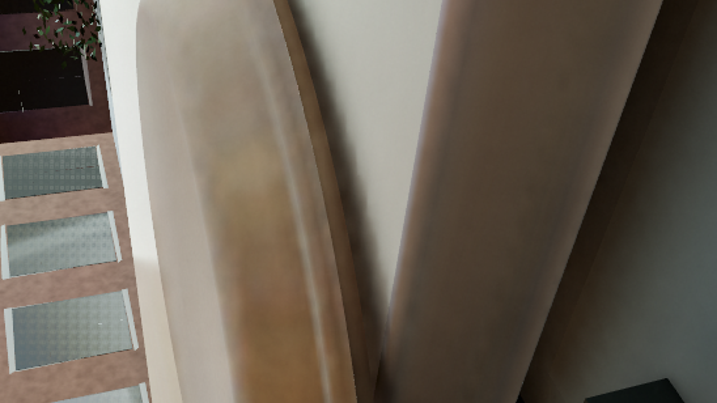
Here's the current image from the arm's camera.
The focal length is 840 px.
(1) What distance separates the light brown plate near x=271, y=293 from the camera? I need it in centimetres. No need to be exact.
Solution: 15 cm
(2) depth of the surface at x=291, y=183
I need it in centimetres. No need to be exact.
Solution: 15 cm
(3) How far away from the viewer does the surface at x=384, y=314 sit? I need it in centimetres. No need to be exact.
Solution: 13 cm
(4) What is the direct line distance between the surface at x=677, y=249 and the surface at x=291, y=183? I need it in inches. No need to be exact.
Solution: 46 in
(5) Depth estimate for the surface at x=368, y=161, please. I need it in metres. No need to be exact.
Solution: 0.13 m
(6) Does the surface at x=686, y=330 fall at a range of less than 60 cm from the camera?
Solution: nope
